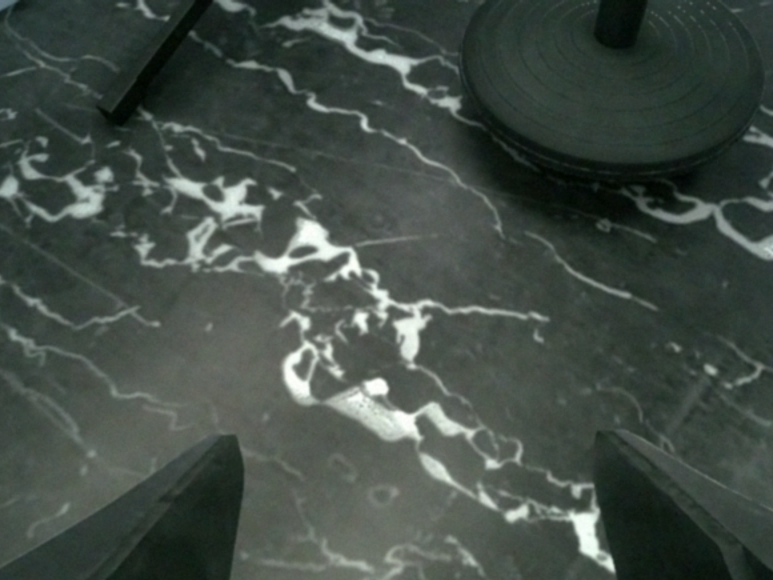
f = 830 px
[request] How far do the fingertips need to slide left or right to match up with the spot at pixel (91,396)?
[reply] 10.0cm left.
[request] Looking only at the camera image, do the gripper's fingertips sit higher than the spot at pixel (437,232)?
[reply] No.
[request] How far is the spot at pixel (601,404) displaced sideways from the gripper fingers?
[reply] 6.4cm right.
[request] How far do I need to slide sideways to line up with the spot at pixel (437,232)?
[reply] 1.3cm right.
